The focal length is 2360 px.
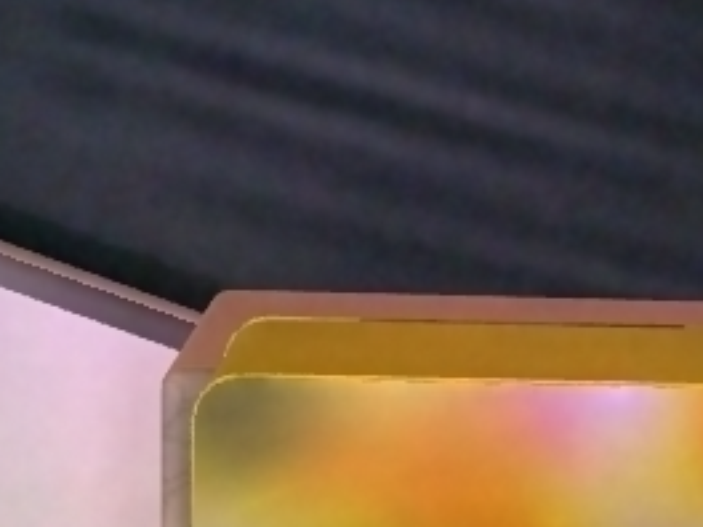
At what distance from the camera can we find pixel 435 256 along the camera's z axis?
0.652ft

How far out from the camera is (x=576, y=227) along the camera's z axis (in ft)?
0.65

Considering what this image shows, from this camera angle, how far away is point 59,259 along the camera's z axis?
0.20 m

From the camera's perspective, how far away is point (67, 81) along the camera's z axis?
0.20m

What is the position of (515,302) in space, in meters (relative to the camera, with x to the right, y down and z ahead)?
(0.009, 0.002, 0.136)

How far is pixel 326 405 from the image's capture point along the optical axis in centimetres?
10.5

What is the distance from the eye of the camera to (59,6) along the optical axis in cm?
19.6

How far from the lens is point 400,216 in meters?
0.20

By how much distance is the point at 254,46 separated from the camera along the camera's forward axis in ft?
0.64

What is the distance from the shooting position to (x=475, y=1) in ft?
0.64
